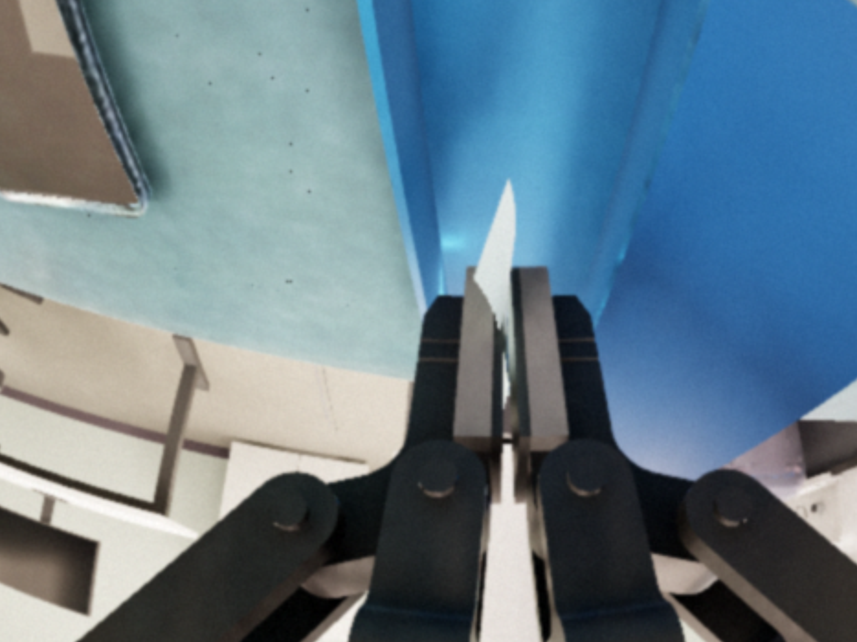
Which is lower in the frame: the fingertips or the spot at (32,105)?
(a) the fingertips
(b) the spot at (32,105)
a
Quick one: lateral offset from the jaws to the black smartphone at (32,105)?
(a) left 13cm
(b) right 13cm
a
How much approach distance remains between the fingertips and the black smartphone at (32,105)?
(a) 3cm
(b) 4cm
b
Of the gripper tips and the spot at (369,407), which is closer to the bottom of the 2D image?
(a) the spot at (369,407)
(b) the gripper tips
a
